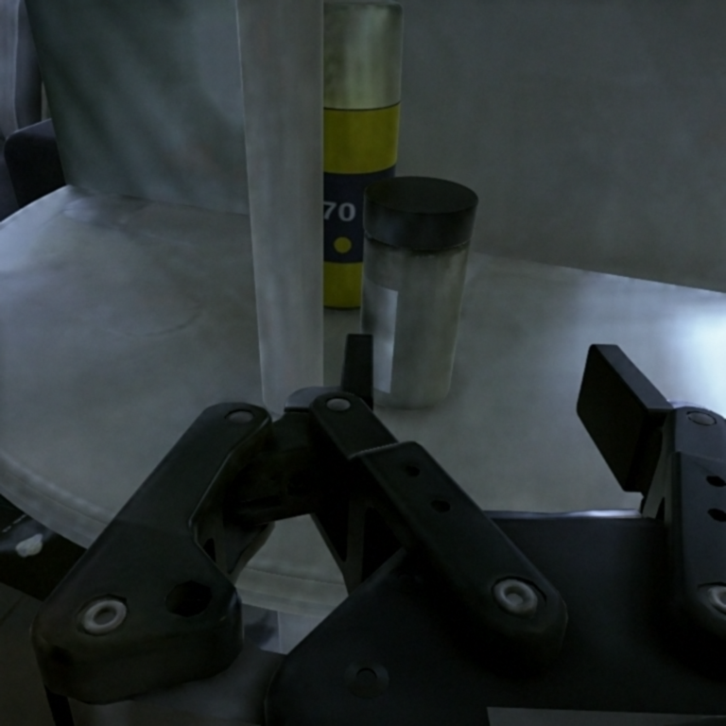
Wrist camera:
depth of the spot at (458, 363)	31.3 cm
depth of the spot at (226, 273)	38.5 cm
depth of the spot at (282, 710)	6.9 cm
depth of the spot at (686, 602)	7.5 cm
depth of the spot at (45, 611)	7.5 cm
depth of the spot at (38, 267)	38.4 cm
